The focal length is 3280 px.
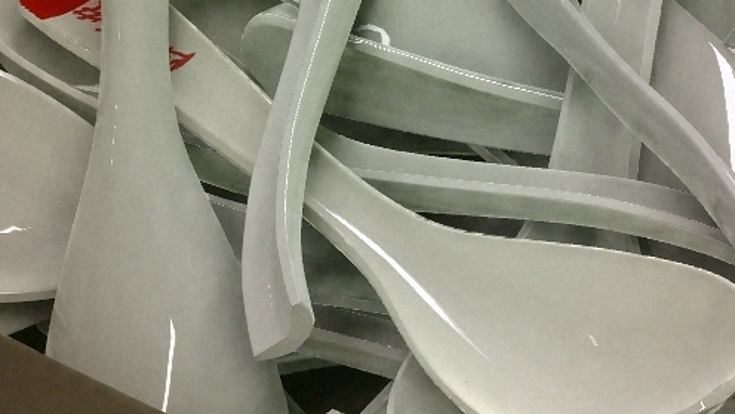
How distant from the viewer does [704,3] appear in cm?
58.4

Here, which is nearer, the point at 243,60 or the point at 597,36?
the point at 597,36

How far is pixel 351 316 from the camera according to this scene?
520 mm

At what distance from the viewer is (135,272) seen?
1.624 feet

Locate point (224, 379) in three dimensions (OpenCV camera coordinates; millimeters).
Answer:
(-21, 26, 491)

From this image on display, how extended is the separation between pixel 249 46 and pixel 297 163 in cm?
5.5

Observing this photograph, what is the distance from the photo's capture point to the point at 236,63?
0.548 m

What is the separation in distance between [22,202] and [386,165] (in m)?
0.058

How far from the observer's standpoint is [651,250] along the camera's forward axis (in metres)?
0.503

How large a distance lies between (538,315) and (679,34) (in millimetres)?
73

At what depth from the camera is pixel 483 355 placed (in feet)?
1.546

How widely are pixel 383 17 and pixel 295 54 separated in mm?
26

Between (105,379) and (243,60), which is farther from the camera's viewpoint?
(243,60)

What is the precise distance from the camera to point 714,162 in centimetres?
47.0

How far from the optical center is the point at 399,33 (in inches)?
21.21

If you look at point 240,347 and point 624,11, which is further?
point 624,11

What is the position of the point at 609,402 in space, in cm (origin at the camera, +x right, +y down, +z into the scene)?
(3.4, 2.7, 45.6)
